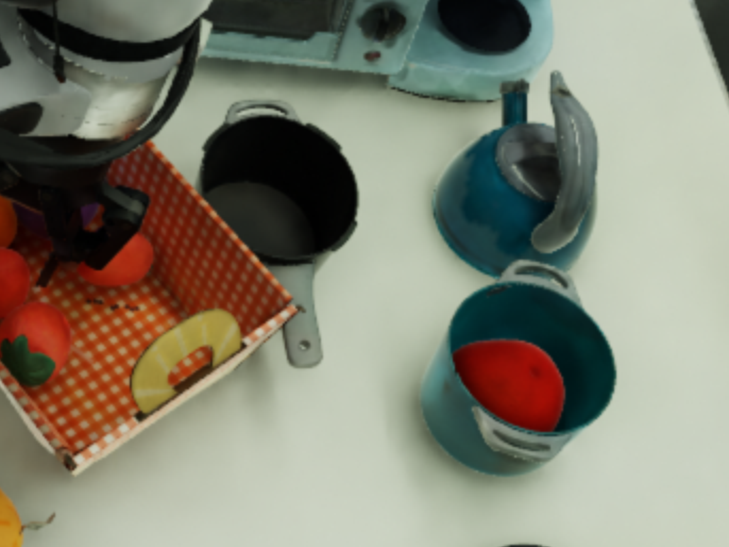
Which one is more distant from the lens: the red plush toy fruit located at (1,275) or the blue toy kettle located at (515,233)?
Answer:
the blue toy kettle
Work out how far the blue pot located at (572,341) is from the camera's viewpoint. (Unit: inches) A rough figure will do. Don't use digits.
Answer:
thirty-two inches
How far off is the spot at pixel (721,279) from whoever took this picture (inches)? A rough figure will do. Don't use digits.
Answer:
thirty-seven inches
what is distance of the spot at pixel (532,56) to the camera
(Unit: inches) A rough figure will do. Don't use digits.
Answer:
thirty-nine inches
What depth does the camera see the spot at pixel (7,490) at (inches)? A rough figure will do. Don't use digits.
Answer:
twenty-eight inches
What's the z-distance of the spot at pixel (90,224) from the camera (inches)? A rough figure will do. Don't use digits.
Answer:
thirty-three inches
